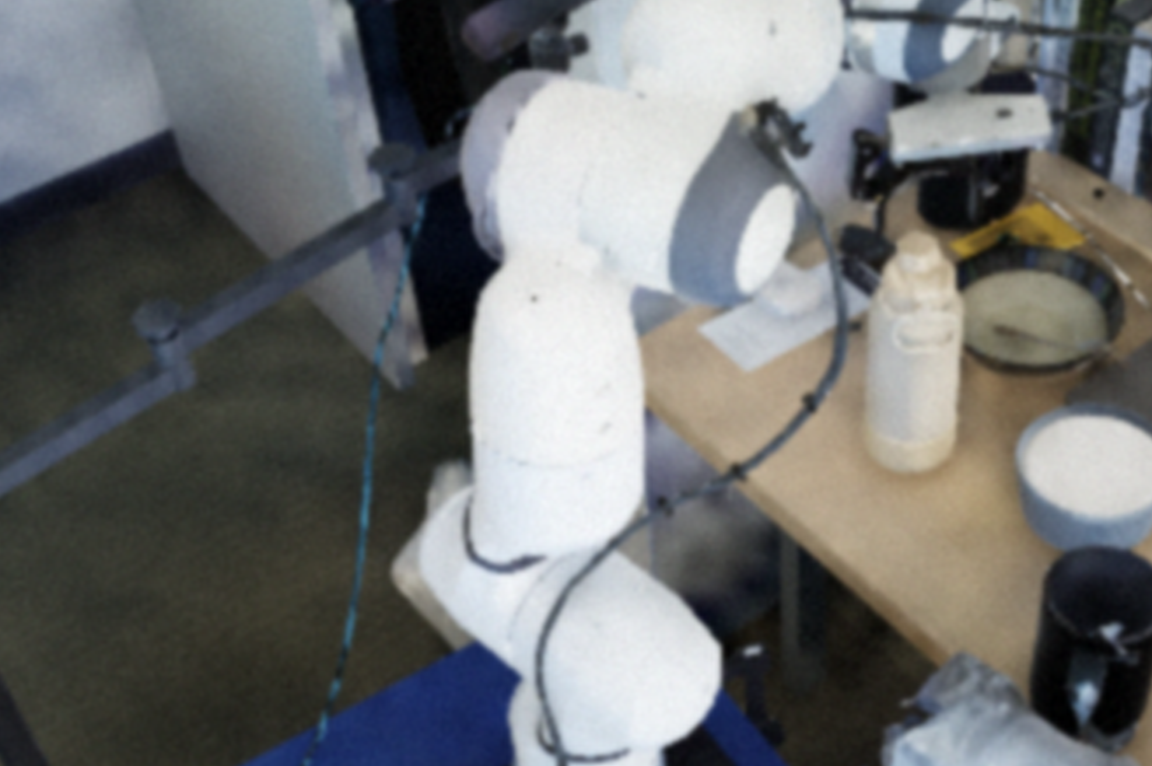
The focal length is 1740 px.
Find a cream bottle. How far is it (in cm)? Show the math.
Position in the image: (901, 435)
Endpoints: (868, 376), (958, 380)
Size in pixels = √((958 − 868)² + (380 − 376)²) = 90 px
Real size ≈ 8.8 cm
Depth = focal length × real size / size in pixels = 1740 × 8.8 / 90 = 170.1 cm
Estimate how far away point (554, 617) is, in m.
1.182
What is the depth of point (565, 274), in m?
1.045
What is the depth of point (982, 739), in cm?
138.6
